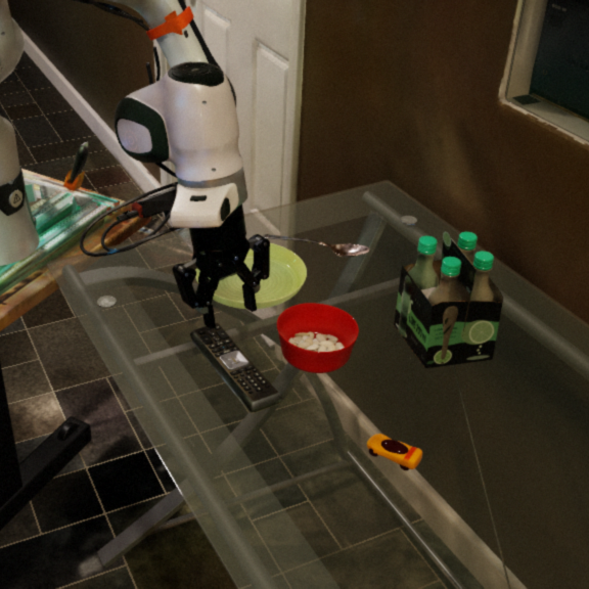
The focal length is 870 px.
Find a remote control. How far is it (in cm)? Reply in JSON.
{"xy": [205, 341], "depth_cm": 127.7}
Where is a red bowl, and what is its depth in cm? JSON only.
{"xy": [311, 363], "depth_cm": 124.0}
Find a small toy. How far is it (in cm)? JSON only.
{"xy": [407, 462], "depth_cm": 109.3}
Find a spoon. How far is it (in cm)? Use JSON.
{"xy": [355, 251], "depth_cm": 152.4}
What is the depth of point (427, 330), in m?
1.24
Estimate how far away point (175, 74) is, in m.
1.05
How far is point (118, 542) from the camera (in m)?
1.90
